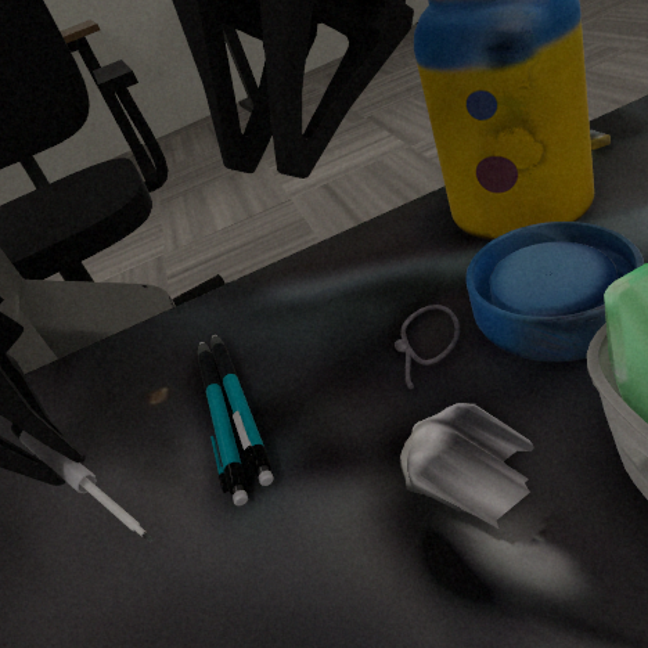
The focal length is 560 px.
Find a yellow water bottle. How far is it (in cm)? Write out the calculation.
Pixel: (521, 81)
Edges: (425, 101), (584, 65)
Apparent size = √((584 - 425)² + (101 - 65)²) = 163 px
True size ≈ 9.8 cm
Distance from the camera = focal length · true size / apparent size = 560 · 9.8 / 163 = 33.7 cm
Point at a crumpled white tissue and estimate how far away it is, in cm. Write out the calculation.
Pixel: (429, 463)
Edges: (411, 434), (524, 482)
Apparent size = √((524 - 411)² + (482 - 434)²) = 123 px
True size ≈ 5.2 cm
Distance from the camera = focal length · true size / apparent size = 560 · 5.2 / 123 = 23.7 cm
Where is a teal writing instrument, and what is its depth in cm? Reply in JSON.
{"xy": [231, 464], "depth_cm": 29.1}
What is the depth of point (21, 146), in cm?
135.6
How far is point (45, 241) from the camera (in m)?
1.085
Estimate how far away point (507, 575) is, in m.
0.216
